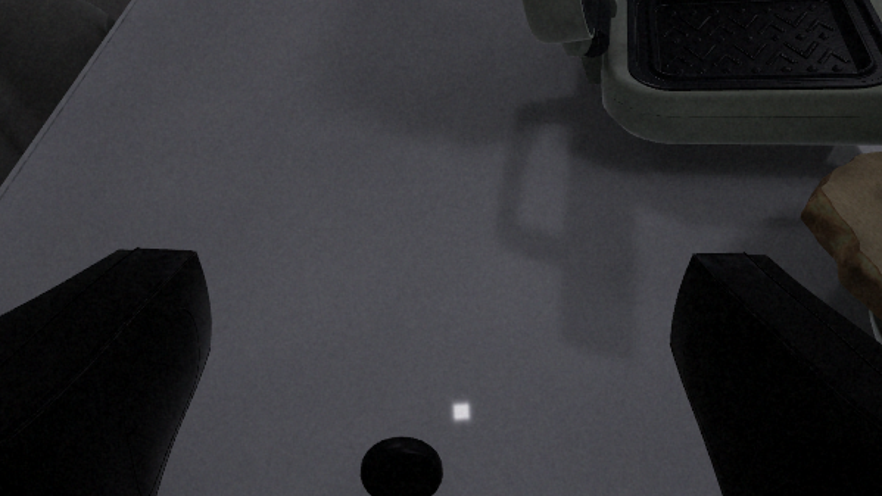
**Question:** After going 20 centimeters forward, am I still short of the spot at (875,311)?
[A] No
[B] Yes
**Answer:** A

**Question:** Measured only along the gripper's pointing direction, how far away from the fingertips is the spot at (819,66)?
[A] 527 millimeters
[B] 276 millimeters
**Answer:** B

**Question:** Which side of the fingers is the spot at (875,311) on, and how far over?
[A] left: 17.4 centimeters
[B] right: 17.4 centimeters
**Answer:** B

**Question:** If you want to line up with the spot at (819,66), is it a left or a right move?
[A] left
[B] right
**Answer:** B

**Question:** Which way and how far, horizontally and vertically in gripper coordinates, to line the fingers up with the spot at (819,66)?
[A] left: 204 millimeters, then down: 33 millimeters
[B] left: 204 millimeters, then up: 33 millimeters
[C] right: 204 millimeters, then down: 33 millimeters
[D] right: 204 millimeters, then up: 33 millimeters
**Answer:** C

